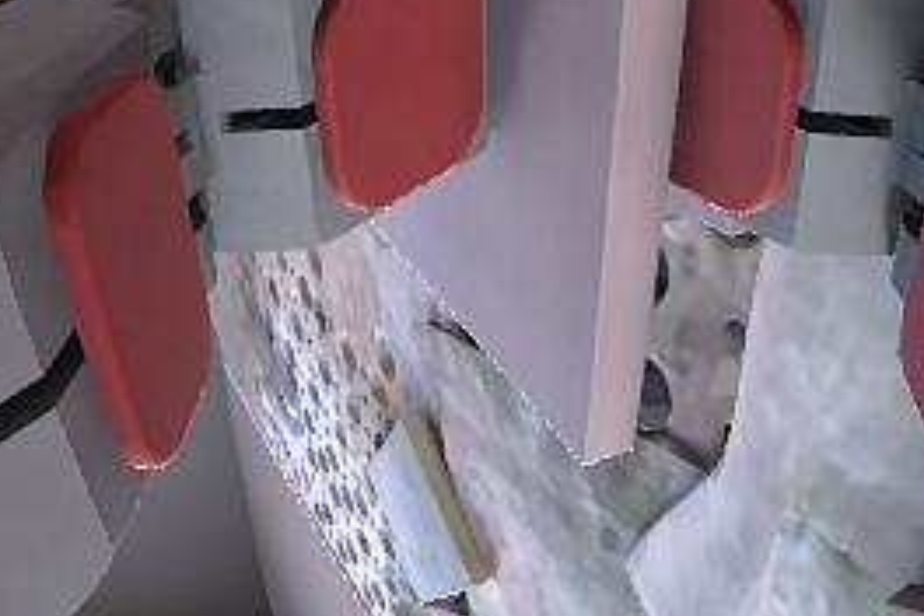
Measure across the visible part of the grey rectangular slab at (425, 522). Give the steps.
Actual size ≈ 9.9 cm
Endpoints: (388, 434), (455, 591)
Size in pixels = √((455 − 388)² + (591 − 434)²) = 171 px
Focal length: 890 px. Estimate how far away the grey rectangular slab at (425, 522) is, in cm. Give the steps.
Depth = focal length × actual size / size in pixels = 890 × 9.9 / 171 = 51.5 cm
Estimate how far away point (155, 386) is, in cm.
6.7
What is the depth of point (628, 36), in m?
0.098
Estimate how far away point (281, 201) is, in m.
0.101
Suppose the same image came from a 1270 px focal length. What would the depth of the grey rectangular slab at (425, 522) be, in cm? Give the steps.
Depth = focal length × actual size / size in pixels = 1270 × 9.9 / 171 = 73.5 cm
